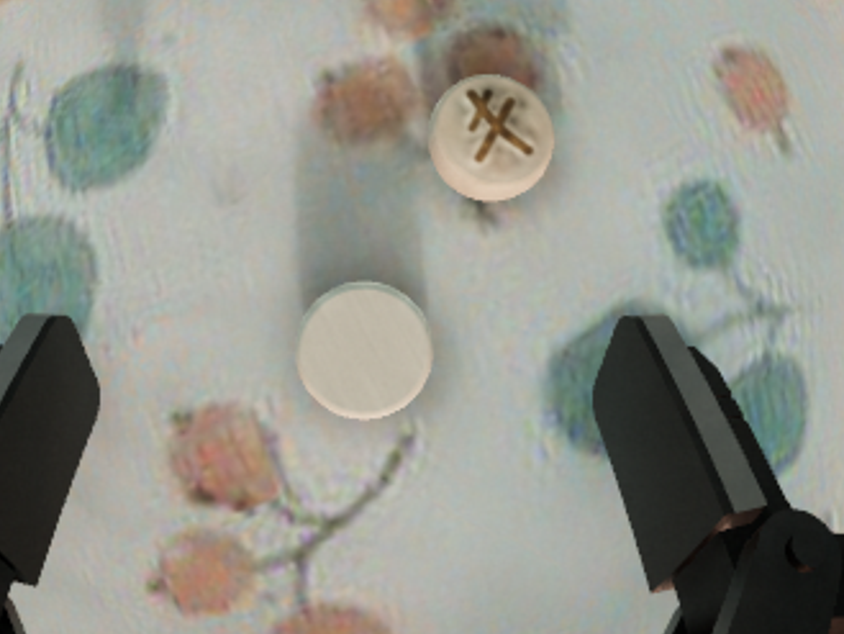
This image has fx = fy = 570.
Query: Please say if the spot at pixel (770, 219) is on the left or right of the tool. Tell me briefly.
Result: Easy: right.
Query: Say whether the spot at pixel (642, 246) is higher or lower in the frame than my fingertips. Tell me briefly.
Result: The spot at pixel (642, 246) is higher in the frame.
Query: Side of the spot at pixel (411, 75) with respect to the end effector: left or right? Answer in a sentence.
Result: That's right.
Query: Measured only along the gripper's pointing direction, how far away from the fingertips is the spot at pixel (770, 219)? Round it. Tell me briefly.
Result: Still 0.03 m.
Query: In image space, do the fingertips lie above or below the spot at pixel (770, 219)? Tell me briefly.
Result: In the shot, the fingertips are below the spot at pixel (770, 219).
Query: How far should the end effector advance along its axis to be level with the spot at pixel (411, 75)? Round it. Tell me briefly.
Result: 0.05 m from the fingertips.
